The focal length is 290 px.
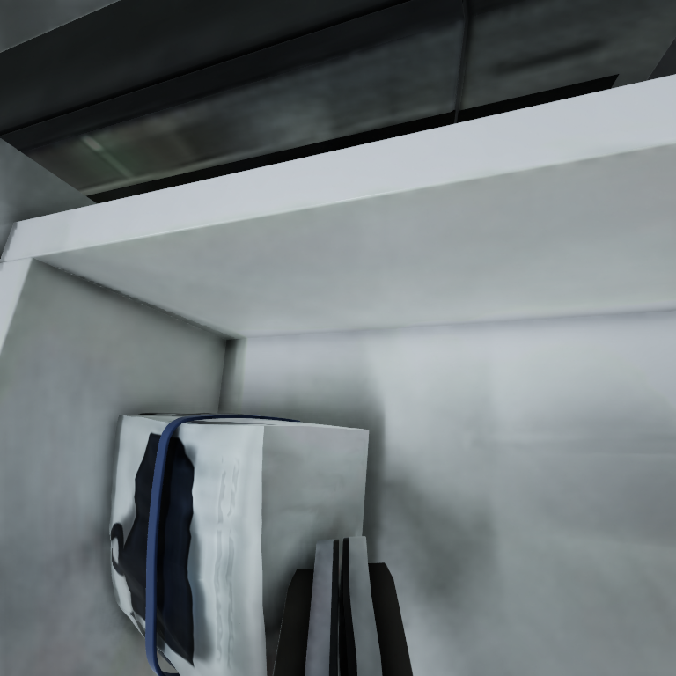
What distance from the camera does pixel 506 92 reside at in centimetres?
14.8

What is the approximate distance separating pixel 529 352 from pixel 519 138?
11.4cm

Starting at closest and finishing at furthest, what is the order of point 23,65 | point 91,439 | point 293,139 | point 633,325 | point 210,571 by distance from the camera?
point 210,571 < point 91,439 < point 633,325 < point 293,139 < point 23,65

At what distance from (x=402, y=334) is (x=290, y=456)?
10.1 centimetres

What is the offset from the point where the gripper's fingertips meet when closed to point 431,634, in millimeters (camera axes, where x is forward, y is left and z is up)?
(37, -41, -61)

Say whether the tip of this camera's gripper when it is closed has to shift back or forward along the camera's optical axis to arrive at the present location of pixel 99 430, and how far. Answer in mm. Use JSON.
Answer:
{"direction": "forward", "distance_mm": 24}

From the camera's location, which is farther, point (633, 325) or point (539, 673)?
point (633, 325)

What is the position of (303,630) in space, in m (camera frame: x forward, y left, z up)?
(0.069, 0.008, -0.068)

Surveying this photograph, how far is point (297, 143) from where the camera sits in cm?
17.7

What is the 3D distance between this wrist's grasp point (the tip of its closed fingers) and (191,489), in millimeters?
51

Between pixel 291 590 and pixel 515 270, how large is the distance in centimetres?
12.0

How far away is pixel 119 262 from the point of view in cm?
10.1

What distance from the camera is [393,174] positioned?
70mm

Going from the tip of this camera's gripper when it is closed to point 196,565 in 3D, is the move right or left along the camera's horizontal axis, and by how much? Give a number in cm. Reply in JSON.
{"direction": "left", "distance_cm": 4.3}

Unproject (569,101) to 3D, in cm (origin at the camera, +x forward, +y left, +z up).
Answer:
(6.3, -5.0, 5.1)

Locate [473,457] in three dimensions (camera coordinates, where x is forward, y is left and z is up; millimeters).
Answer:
(142, -66, -58)

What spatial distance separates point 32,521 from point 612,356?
23.8cm

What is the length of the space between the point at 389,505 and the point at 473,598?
0.049 metres

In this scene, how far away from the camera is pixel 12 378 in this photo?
0.092 meters

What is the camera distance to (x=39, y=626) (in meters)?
0.094

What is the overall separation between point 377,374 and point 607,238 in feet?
0.360

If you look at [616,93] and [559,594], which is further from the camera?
[559,594]

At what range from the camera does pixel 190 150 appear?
18.3 cm

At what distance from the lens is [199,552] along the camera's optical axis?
0.087 meters

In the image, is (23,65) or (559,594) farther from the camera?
(23,65)

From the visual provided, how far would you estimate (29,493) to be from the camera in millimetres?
94

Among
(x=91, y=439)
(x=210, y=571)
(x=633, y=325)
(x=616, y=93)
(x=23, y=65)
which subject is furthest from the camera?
(x=23, y=65)
